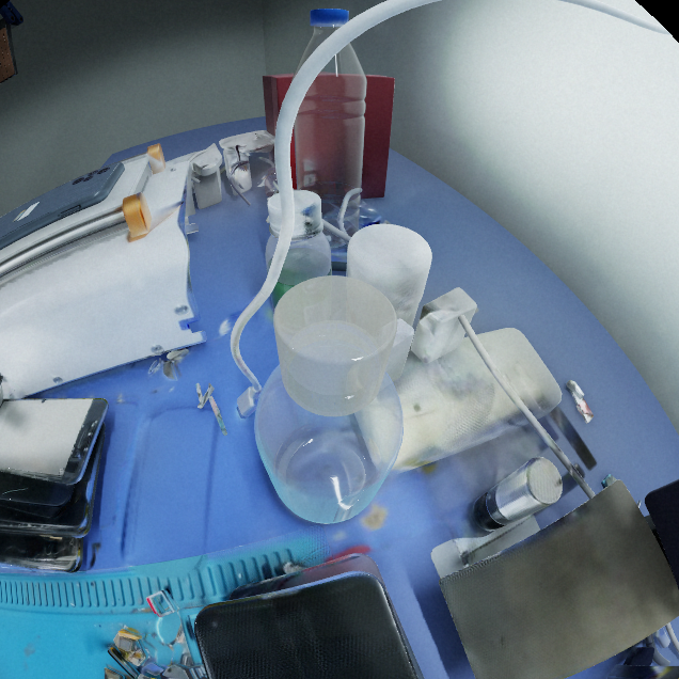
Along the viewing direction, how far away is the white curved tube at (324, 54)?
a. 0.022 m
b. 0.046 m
b. 0.046 m
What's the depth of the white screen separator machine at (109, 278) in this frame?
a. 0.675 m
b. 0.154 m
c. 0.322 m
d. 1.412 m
b. 0.154 m
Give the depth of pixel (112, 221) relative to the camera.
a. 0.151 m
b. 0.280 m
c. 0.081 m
a. 0.151 m
